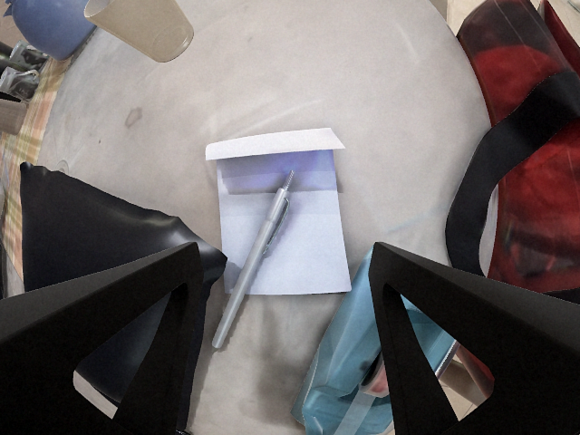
<question>Could you estimate how far the silver pen located at (259, 240) is from the camera?
1: 17.0 centimetres
2: 24.1 centimetres
3: 11.9 centimetres
4: 34.4 centimetres</question>
<answer>1</answer>
<question>From the camera, how far is the surface at (575, 178)?
1: 9.8 centimetres
2: 17.4 centimetres</question>
<answer>1</answer>
<question>Camera-to-surface at (499, 265) range?
1: 9.7 centimetres
2: 17.5 centimetres</question>
<answer>2</answer>
